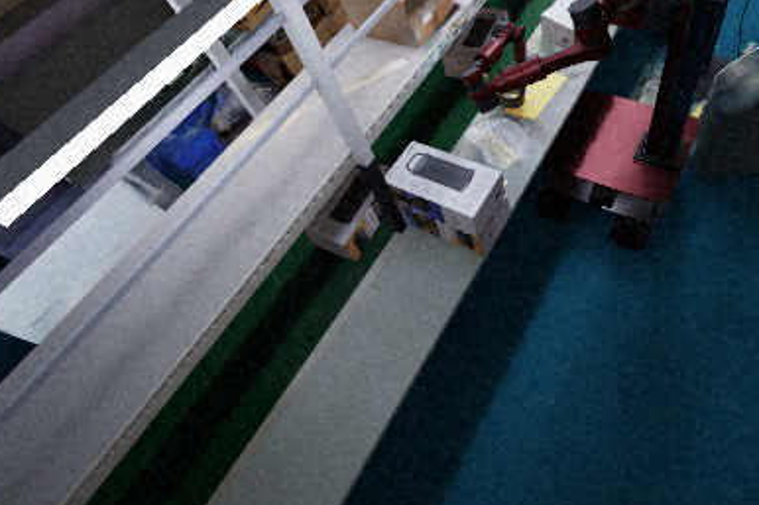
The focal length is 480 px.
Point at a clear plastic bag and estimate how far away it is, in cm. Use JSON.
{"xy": [504, 136], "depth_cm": 190.7}
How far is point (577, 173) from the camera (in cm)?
219.4
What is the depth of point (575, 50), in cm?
142.6
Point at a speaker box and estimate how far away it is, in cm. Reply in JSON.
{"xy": [417, 221], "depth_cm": 170.1}
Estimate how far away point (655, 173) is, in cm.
211.4
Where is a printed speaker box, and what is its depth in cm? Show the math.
Location: (419, 189)
Edges: (395, 164), (497, 208)
Size in the image = √((497 - 395)² + (208 - 164)²) = 111 px
Real size ≈ 37.3 cm
Distance = focal length · real size / size in the image = 480 · 37.3 / 111 = 161.3 cm
